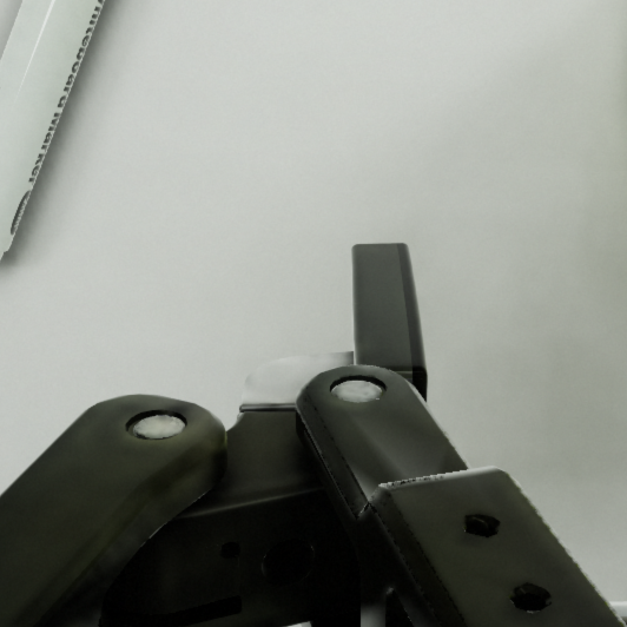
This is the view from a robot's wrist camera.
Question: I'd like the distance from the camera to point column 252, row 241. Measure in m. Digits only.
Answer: 0.28

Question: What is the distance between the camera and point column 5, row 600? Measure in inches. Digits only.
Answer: 4

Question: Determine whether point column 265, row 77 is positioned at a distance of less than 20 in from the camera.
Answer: Yes.

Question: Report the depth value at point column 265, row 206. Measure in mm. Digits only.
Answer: 278

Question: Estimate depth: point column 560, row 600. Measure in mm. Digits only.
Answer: 90

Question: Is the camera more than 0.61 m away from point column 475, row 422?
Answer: No.

